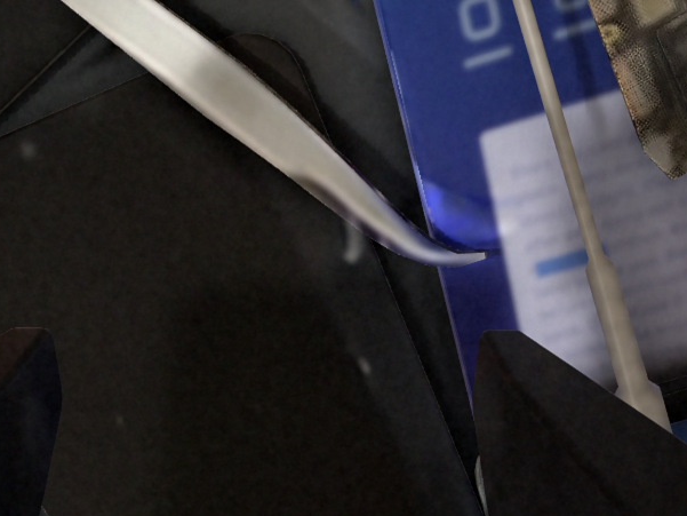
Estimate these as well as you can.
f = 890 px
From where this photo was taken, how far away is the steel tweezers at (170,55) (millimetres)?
148 mm
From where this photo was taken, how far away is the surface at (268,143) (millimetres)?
150 mm
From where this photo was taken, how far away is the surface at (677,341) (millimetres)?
170 mm
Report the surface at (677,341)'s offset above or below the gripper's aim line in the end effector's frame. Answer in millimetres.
down by 34 mm
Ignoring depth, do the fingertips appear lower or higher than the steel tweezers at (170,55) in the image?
lower
